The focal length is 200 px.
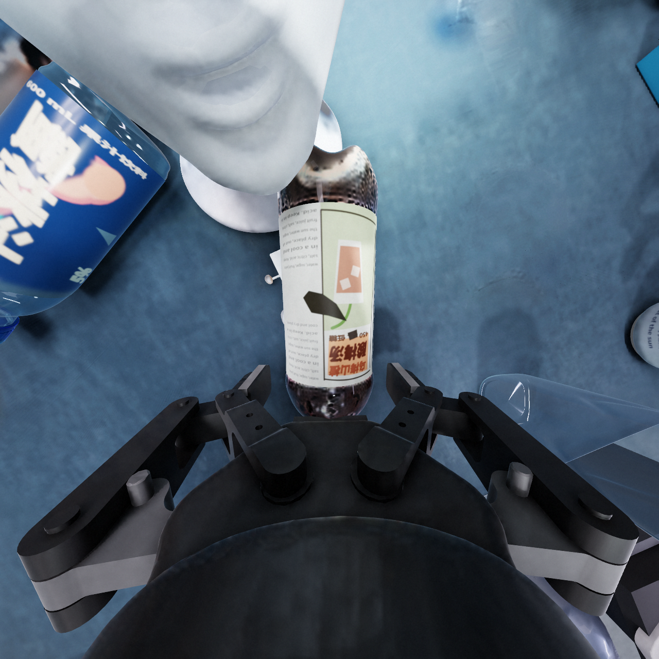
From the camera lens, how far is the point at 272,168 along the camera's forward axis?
0.070 m

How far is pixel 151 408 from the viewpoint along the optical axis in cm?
18.6

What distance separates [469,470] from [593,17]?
43.3 cm

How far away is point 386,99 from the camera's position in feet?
0.588

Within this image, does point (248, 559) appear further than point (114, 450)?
No

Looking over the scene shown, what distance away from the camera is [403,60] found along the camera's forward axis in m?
0.178

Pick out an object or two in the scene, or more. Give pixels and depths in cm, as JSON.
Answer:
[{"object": "drink bottle", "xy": [341, 189], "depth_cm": 10.2}]

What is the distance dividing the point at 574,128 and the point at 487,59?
0.102m

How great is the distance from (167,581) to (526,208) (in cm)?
29.5

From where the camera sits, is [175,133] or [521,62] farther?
[521,62]

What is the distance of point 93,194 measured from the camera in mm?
134

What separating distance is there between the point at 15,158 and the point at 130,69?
0.157 m

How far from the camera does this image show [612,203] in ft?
0.608

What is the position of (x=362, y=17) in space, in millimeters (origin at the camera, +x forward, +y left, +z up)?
(177, -30, 279)

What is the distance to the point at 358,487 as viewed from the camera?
5.3cm

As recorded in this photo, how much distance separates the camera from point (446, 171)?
0.182 meters

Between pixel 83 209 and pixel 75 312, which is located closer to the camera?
pixel 83 209

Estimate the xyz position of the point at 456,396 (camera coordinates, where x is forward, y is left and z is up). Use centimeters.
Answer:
(18.9, -12.2, -6.4)
